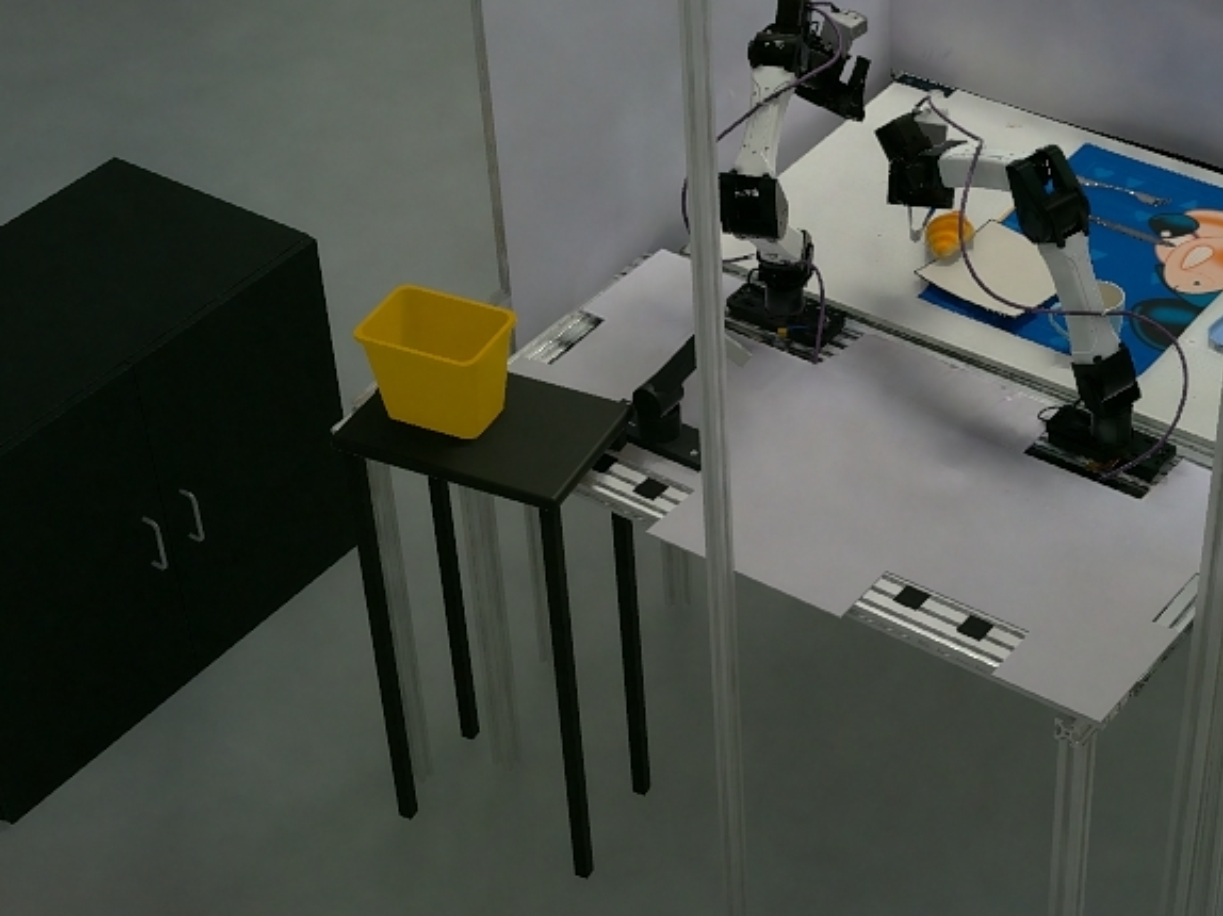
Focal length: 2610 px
Is the yellow bin at (420, 384) more than 29 cm wide, edge to edge? True or false? Answer: false
What's the depth to the yellow bin at (420, 384)? Answer: Estimated at 389 cm.
